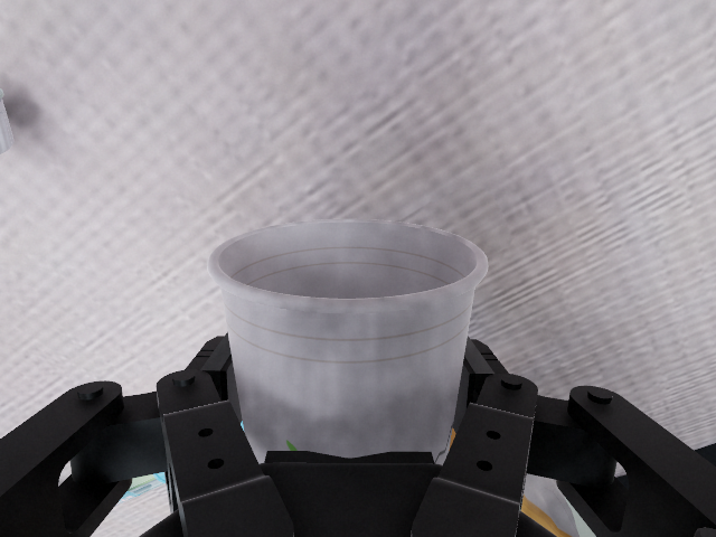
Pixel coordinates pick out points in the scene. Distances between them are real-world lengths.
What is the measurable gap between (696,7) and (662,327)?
18.1 centimetres

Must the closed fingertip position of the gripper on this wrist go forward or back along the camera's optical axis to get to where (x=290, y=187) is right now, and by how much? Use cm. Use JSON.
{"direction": "forward", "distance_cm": 8.3}

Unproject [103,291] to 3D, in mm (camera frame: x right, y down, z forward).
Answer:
(-153, 14, 275)

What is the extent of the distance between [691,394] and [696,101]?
213 millimetres

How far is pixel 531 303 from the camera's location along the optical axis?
275 mm

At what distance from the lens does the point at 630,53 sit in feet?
0.65

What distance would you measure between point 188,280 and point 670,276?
28.0 cm

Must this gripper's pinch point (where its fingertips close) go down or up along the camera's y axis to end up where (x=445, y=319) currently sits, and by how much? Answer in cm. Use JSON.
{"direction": "up", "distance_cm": 1.7}

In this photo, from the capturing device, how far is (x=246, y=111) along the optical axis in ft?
0.70

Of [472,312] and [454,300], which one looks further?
[472,312]

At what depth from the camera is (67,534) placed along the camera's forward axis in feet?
0.28

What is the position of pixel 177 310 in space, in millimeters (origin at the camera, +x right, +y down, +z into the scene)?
(-112, 26, 282)

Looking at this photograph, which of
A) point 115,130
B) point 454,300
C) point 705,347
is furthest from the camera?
point 705,347

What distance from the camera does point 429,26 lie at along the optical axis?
0.19 metres

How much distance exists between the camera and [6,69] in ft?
0.67

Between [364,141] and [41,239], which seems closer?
[364,141]

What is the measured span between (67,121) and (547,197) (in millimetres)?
240

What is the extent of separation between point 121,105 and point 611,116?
0.750 ft

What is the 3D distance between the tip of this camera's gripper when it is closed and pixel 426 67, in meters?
0.13

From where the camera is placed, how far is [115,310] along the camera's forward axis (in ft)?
0.93

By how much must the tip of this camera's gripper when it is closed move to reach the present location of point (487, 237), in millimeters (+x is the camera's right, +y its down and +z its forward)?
(74, -45, 98)

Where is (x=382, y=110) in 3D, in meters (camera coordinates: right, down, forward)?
(0.011, -0.074, 0.212)

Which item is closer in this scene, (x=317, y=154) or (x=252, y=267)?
(x=252, y=267)

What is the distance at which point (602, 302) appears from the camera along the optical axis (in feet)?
0.90

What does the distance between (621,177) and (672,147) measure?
0.03 m

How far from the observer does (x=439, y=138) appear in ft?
0.72

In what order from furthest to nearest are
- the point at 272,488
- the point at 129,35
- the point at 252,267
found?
the point at 129,35 → the point at 252,267 → the point at 272,488
